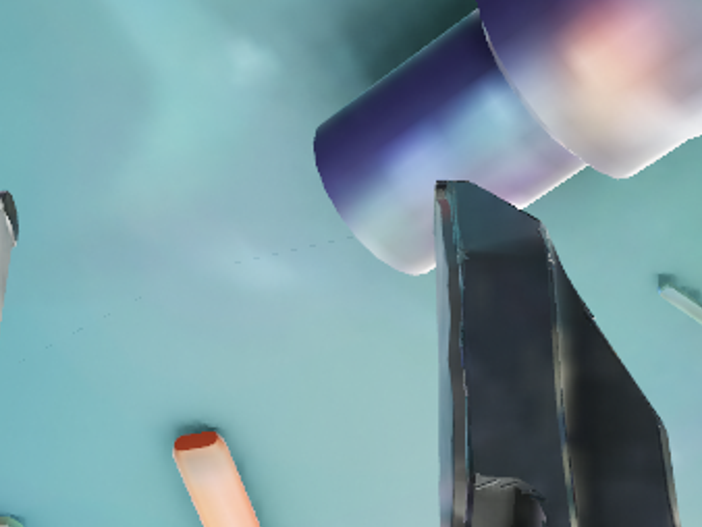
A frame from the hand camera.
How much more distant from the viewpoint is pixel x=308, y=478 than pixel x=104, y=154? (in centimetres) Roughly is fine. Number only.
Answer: 4
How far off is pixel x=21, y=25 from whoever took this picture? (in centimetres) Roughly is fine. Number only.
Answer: 22
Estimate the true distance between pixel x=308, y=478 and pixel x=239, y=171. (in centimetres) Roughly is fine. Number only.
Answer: 6
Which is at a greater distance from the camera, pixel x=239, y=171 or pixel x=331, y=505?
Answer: pixel x=331, y=505
